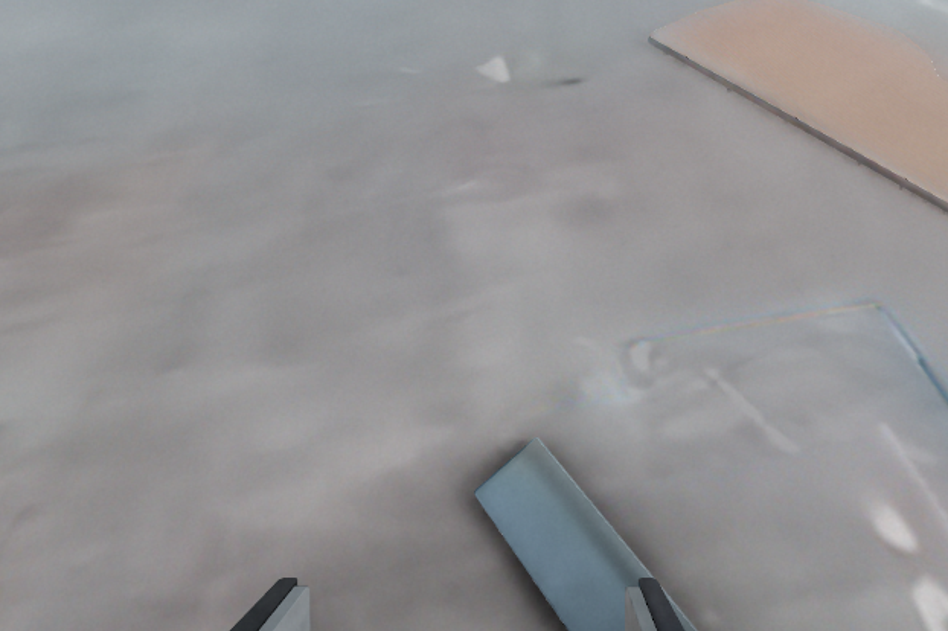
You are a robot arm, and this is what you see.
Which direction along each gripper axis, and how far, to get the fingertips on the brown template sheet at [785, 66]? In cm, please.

23.1cm to the right, 26.9cm up and 23.4cm forward

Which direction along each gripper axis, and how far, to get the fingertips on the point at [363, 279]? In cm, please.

7.4cm to the left, 8.4cm up and 11.8cm forward

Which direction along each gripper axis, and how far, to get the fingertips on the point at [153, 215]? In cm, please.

20.9cm to the left, 12.3cm up and 14.1cm forward

